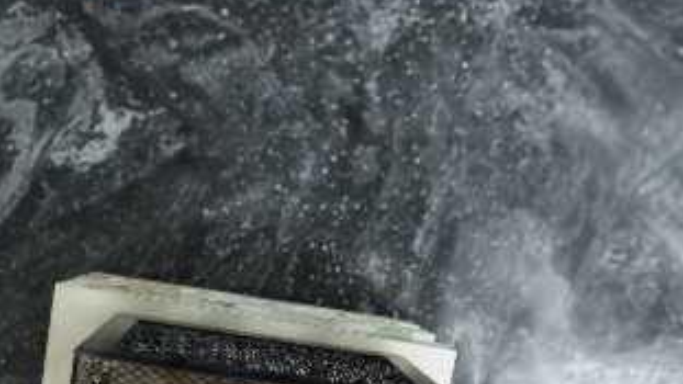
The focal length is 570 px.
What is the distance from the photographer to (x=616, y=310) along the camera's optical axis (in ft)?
0.990

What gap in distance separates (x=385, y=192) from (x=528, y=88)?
8.1 cm

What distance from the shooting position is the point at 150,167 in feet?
0.847

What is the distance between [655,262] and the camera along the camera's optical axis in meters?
0.307

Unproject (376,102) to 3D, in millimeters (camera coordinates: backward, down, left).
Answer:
(-282, -39, -11)

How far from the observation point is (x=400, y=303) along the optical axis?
28.0cm

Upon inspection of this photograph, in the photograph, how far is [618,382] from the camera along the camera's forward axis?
301mm

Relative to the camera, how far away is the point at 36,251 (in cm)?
24.4

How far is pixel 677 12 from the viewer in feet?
1.026

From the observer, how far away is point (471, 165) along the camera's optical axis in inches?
11.42

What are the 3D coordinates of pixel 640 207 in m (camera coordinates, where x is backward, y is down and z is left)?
(-0.306, 0.012, -0.134)

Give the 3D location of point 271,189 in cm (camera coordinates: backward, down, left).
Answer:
(-27.0, 0.1, 3.8)

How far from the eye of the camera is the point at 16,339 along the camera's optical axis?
24.0 cm
